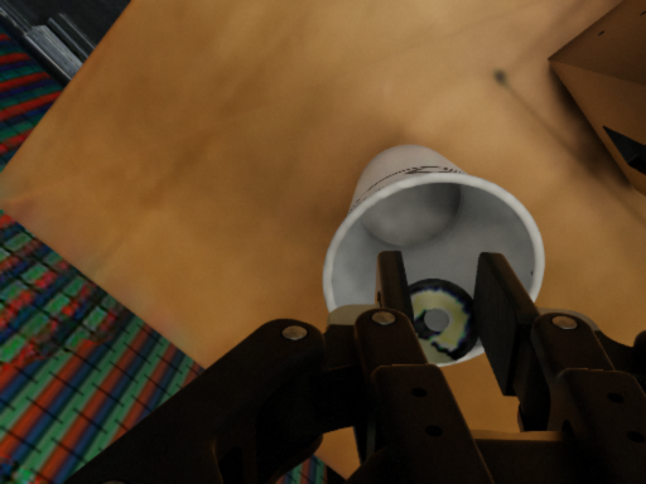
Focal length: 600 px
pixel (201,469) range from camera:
3.3 inches
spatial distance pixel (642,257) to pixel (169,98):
9.7 inches
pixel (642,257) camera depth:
11.9 inches
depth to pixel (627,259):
11.9 inches
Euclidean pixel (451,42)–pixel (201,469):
9.2 inches
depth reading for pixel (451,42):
10.6 inches
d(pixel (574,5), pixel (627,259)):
5.0 inches
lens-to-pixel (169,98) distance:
11.1 inches
